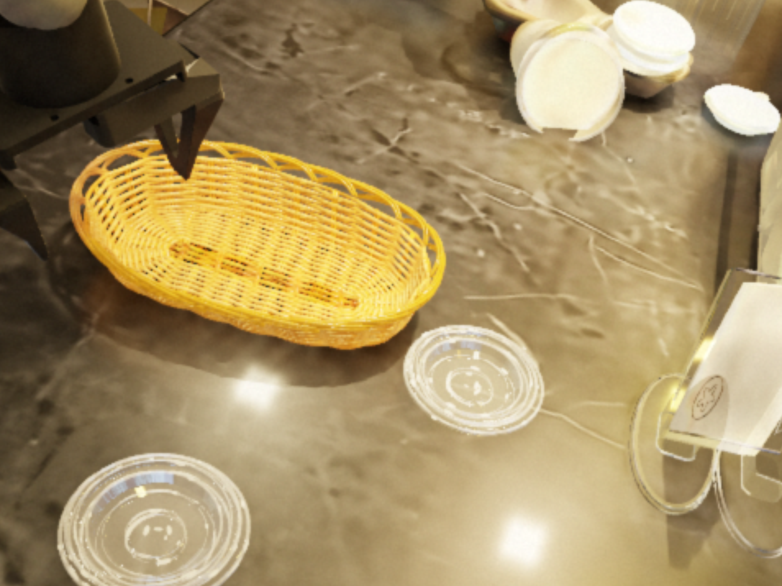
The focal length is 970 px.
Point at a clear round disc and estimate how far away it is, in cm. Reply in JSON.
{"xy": [135, 509], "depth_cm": 50.7}
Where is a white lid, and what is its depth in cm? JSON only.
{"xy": [733, 112], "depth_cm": 95.6}
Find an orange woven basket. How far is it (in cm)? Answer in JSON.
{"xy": [382, 317], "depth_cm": 58.5}
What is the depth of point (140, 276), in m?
0.563
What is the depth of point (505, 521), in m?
0.566
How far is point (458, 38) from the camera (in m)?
0.957
